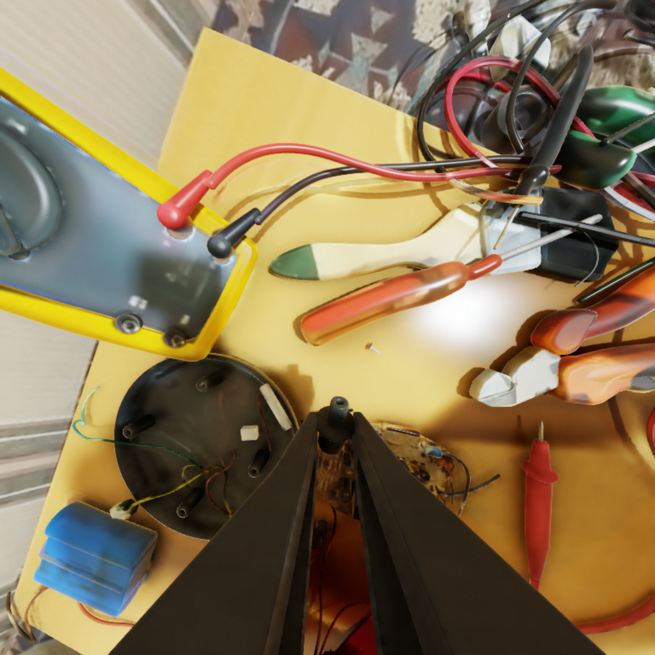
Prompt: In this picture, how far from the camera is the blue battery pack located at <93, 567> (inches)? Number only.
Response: 5.1

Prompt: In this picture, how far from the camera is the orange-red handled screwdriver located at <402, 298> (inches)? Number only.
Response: 4.0

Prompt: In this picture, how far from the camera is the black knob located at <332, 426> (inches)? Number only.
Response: 2.9

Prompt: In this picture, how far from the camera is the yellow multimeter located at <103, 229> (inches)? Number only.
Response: 3.2

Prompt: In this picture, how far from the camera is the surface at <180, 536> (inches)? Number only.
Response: 5.7

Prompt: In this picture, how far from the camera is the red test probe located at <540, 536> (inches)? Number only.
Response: 4.5

